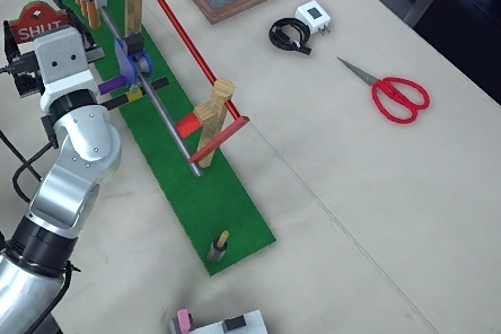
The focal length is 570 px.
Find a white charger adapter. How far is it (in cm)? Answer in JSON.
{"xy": [308, 17], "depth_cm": 97.1}
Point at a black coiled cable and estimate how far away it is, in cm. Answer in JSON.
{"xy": [279, 38], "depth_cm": 95.6}
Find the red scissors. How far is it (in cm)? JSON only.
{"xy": [385, 87], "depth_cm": 92.9}
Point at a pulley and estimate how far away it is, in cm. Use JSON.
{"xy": [133, 45], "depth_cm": 71.1}
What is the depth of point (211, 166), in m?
0.84
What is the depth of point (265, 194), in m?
0.83
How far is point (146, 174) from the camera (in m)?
0.83
